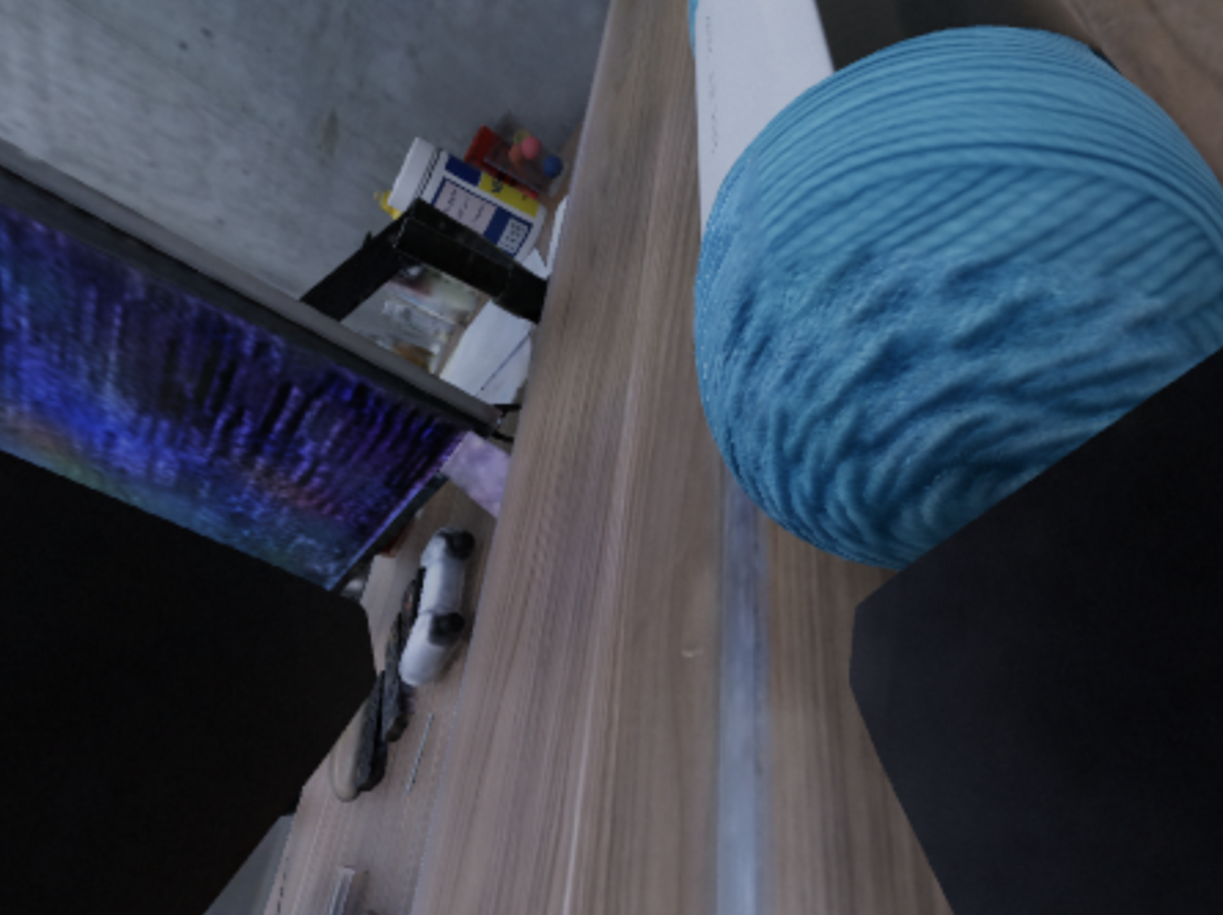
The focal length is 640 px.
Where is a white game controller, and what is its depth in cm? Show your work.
Position in the image: (430, 636)
Edges: (424, 684), (453, 525)
Size in pixels = sqrt((453 - 424)**2 + (684 - 525)**2) = 162 px
Physical size ~ 16.1 cm
Depth = focal length * physical size / size in pixels = 640 * 16.1 / 162 = 63.6 cm
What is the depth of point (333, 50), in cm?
98.9
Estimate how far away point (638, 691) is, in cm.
26.4
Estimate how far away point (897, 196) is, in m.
0.099
